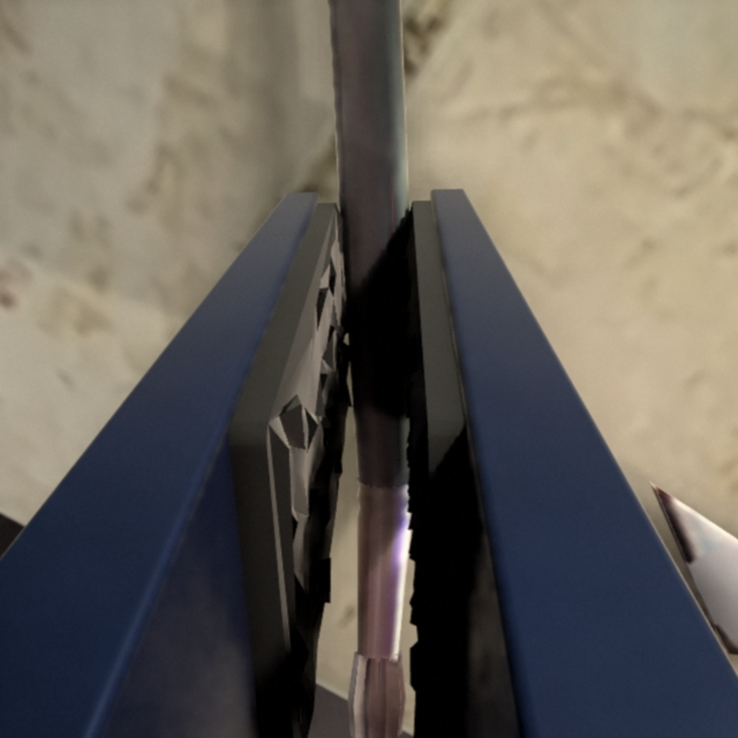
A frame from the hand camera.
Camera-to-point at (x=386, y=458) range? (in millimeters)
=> 92mm, roughly.
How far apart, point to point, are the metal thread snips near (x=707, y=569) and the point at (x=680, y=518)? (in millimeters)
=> Around 10mm, point to point.
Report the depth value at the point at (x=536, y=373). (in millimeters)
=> Around 43mm.
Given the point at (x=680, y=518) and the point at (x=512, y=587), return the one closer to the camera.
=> The point at (x=512, y=587) sits closer.
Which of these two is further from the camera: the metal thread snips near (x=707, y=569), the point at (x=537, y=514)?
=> Looks like the metal thread snips near (x=707, y=569).
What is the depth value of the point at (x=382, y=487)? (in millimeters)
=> I'd estimate 94mm.
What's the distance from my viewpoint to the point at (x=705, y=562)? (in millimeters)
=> Maybe 113mm.
